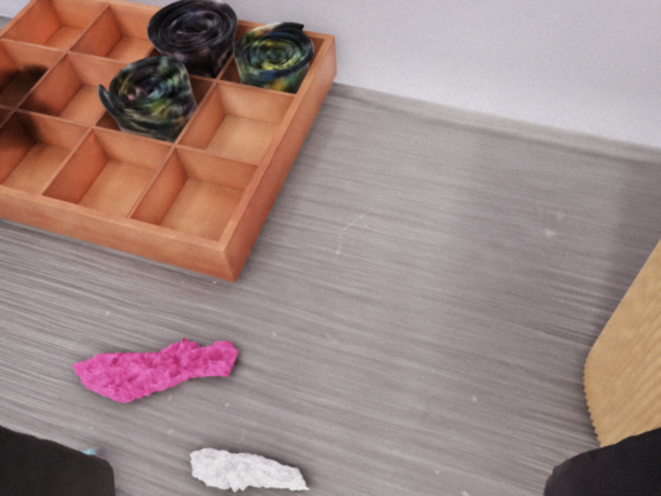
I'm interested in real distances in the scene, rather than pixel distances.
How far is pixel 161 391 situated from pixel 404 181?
271mm

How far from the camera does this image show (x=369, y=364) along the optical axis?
0.418 m

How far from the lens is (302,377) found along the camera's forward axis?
0.416 metres

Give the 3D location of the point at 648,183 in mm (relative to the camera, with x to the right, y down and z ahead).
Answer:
(279, -56, 495)

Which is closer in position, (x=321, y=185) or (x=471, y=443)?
(x=471, y=443)

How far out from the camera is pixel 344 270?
46.4cm

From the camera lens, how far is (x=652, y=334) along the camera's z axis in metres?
0.282

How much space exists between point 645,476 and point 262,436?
1.162 feet

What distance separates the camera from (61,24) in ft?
2.168

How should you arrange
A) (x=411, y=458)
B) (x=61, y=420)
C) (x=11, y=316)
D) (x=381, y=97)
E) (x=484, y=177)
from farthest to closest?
1. (x=381, y=97)
2. (x=484, y=177)
3. (x=11, y=316)
4. (x=61, y=420)
5. (x=411, y=458)

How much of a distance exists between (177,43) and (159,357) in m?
0.304

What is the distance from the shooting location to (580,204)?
48.7 centimetres

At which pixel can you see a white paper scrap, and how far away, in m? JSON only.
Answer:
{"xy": [241, 467], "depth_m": 0.365}

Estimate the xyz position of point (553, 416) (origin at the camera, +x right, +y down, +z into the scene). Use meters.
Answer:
(0.155, 0.116, 0.390)

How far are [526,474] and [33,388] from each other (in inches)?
14.10

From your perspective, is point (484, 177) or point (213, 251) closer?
point (213, 251)

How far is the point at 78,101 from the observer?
0.590 metres

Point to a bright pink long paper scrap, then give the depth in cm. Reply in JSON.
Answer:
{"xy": [121, 375], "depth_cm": 41.2}

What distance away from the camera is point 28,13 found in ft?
2.011
